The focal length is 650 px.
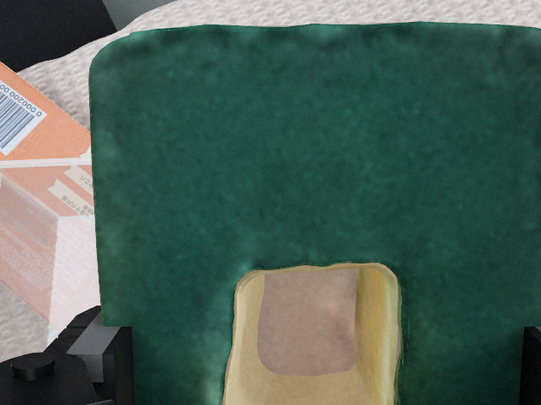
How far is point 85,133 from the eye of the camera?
33.1 centimetres

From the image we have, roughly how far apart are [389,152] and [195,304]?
1.42 inches

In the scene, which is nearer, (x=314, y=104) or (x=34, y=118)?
(x=314, y=104)

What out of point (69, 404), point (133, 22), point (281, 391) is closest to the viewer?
point (69, 404)

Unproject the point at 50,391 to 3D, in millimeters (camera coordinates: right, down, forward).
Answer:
(-25, 22, 75)

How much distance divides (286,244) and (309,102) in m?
0.02

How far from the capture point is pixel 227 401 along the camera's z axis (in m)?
0.10

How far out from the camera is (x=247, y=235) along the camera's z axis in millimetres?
94

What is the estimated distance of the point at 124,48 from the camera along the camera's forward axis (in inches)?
3.53

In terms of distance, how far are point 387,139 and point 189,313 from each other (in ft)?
0.13

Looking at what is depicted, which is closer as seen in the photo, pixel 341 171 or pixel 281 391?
pixel 341 171

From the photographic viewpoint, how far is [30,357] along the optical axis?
0.08 m

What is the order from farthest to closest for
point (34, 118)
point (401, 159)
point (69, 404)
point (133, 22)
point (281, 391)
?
point (133, 22) > point (34, 118) > point (281, 391) > point (401, 159) > point (69, 404)

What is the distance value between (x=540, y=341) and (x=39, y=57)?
0.53 meters

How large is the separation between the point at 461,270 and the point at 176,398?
0.155 ft

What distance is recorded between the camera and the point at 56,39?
1.753 ft

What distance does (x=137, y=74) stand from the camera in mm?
90

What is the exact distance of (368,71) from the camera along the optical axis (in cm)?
8.9

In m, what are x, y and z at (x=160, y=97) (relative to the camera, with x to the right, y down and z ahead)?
(-0.015, -0.015, 0.091)

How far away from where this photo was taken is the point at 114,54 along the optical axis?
0.09m

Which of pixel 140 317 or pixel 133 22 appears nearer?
pixel 140 317

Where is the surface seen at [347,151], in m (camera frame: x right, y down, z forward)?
(0.011, -0.007, 0.091)

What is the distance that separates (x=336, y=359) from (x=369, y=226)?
0.04m
